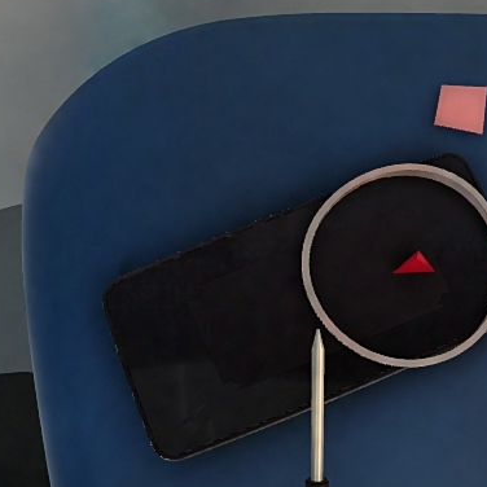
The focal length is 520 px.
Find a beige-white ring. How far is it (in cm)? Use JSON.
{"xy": [453, 181], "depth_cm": 20.1}
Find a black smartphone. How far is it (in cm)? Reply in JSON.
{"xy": [246, 324], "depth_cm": 19.7}
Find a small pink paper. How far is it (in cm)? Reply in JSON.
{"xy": [463, 106], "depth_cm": 21.9}
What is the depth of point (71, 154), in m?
0.24
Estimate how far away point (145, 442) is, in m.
0.21
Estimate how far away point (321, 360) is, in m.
0.12
